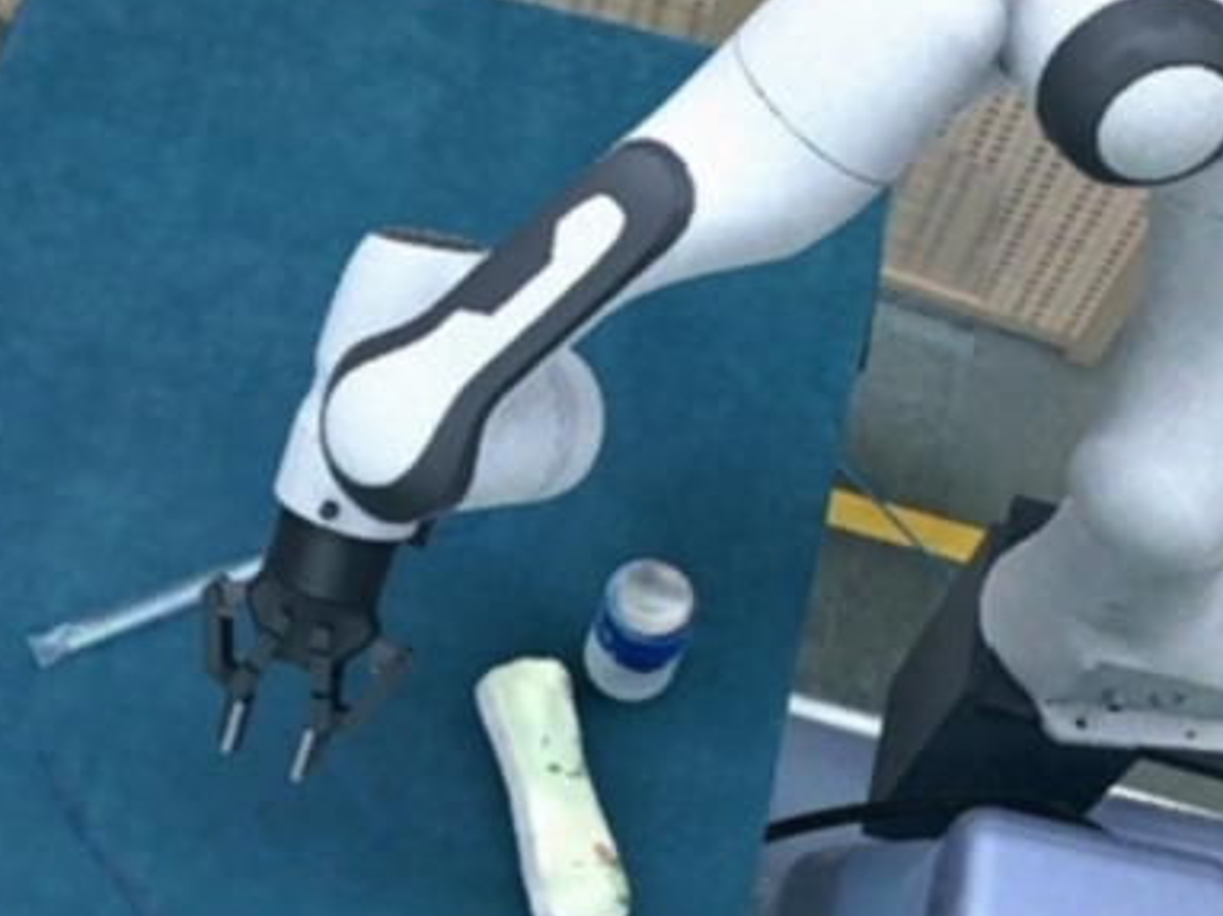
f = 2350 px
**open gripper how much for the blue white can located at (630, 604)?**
0.06 m

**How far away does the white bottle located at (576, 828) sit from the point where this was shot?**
1.53 m

